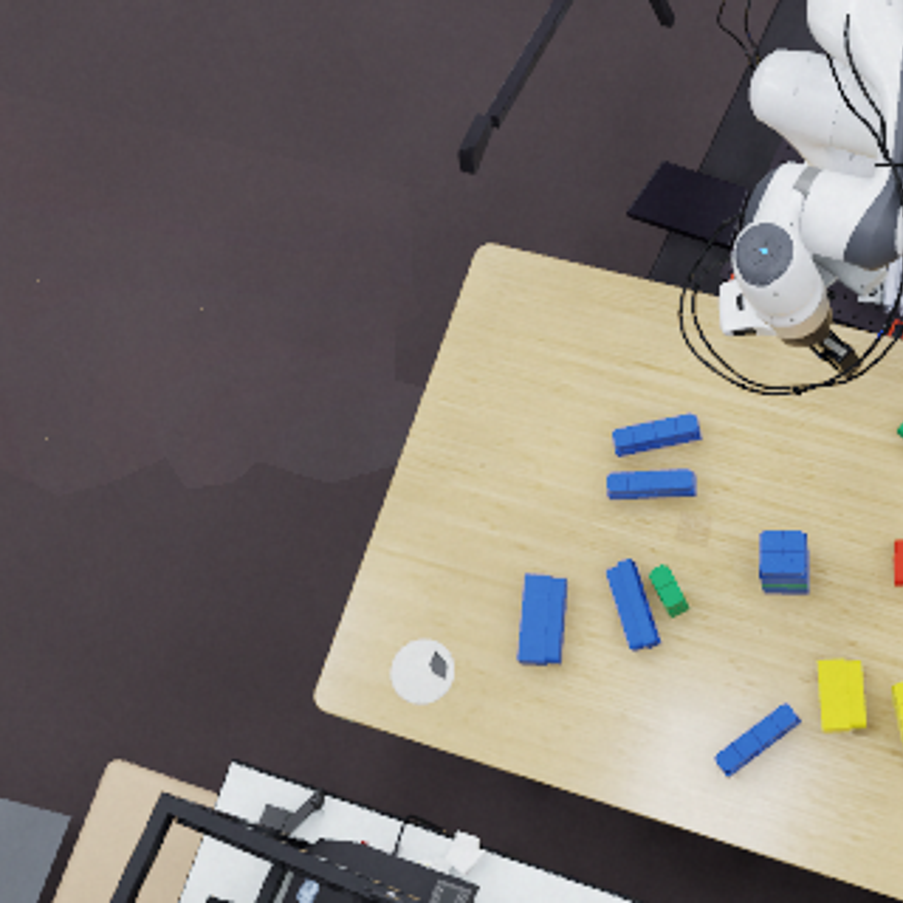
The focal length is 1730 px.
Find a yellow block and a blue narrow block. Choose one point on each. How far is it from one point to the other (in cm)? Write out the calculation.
Yellow block: at (842, 695), depth ≈ 232.3 cm
Blue narrow block: at (737, 754), depth ≈ 231.7 cm
Offset in the image plane ≈ 16.2 cm
Depth offset = 232.3 - 231.7 = 0.6 cm
Distance = √(offset in the image plane² + depth offset²) = √(16.2² + 0.6²) = 16.2 cm
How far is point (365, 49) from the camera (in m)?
3.756
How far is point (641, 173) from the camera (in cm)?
353.2
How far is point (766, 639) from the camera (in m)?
2.398
